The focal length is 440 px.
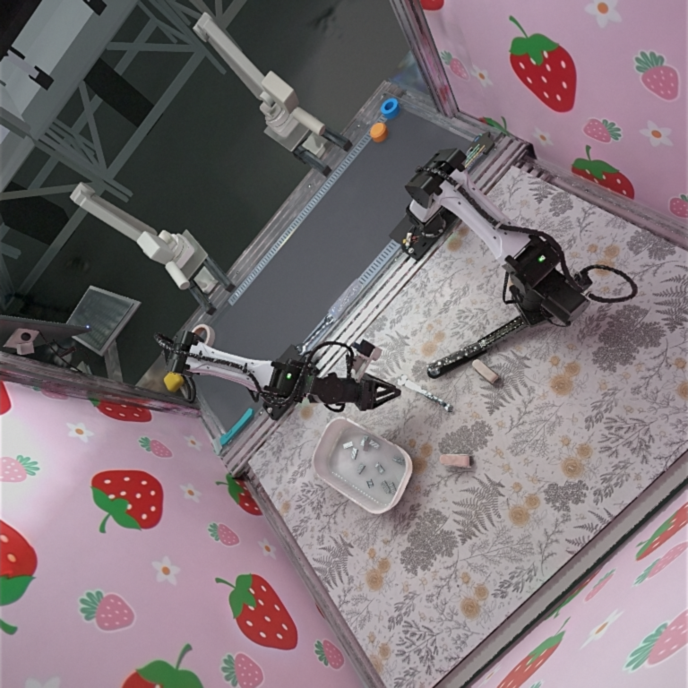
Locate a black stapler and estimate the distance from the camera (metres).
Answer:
(477, 351), 1.048 metres

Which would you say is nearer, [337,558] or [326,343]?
[326,343]

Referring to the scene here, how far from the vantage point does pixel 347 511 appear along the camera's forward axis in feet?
3.649

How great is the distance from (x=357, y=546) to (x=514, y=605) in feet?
1.189

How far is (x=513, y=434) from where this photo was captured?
97.7 cm

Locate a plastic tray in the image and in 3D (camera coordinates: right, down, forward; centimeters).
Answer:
(333, 455), at (-2.7, 29.6, 117.2)

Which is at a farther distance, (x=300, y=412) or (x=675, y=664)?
(x=300, y=412)

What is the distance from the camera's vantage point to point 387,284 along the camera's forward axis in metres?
1.242

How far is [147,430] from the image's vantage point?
1204 millimetres

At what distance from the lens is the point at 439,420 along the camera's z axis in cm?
106.6

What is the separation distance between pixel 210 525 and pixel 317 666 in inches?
15.27

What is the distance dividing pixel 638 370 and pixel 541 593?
48.8cm

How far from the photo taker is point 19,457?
853mm

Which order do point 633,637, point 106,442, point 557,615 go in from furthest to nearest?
point 106,442 > point 557,615 > point 633,637

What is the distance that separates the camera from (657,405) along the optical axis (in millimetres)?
867

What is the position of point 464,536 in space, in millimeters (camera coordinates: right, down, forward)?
(263, 420, 966)

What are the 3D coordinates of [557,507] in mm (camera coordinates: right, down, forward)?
(434, 332, 898)

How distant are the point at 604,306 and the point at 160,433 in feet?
3.810

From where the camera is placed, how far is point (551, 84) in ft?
2.997
